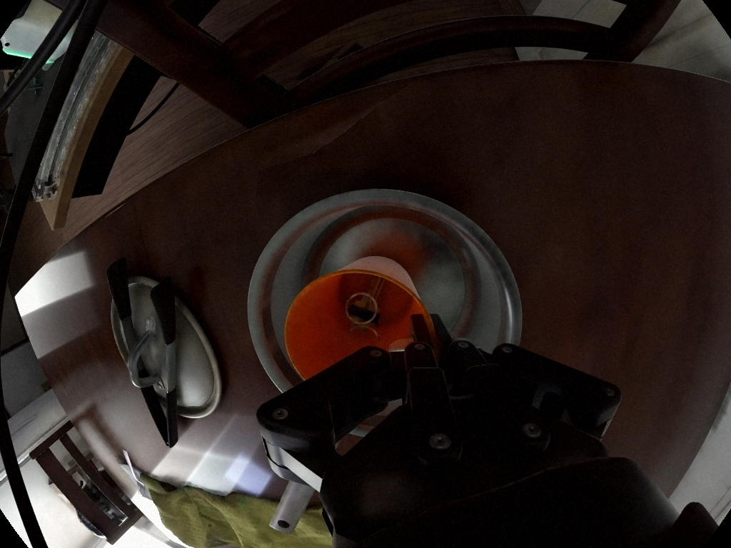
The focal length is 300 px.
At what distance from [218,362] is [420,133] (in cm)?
29.1

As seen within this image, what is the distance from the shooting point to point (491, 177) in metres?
0.197

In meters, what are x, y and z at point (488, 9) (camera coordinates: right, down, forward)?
(0.436, -0.935, 0.700)

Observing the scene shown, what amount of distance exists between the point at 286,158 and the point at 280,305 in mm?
114

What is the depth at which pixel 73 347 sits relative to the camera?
1.180 ft

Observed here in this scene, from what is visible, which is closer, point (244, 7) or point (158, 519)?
point (158, 519)

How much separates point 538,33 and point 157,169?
1.406 metres

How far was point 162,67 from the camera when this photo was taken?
12.6 cm

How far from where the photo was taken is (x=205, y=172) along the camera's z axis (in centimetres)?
22.9

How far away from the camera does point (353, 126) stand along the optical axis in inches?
7.96

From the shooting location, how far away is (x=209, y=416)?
12.37 inches

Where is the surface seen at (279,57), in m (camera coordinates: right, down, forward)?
(-0.064, -0.162, 0.176)

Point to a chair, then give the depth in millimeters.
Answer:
(99, 481), 552 millimeters

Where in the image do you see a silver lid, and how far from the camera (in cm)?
(199, 382), 28.9 cm

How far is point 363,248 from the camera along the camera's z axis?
0.726 feet

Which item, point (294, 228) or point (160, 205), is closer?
point (294, 228)

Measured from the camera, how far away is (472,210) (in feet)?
0.675

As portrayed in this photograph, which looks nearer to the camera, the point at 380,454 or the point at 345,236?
the point at 380,454

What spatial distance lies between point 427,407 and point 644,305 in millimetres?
276
